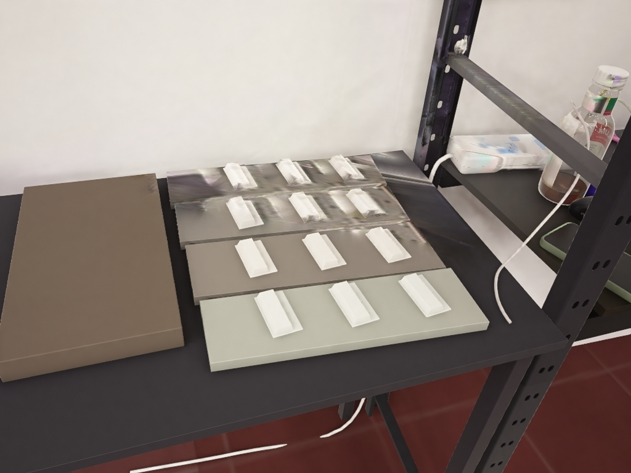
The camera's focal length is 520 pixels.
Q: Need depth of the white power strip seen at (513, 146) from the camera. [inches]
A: around 34.6 inches
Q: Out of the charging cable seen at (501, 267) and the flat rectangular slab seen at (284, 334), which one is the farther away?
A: the charging cable
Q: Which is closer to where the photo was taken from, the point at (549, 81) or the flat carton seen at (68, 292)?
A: the flat carton seen at (68, 292)
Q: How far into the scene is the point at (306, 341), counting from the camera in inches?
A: around 21.4 inches
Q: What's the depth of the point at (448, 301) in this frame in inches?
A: around 23.8 inches
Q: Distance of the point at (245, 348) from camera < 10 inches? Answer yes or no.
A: no
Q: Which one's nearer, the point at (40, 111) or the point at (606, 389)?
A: the point at (40, 111)
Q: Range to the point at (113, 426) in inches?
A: around 18.5 inches
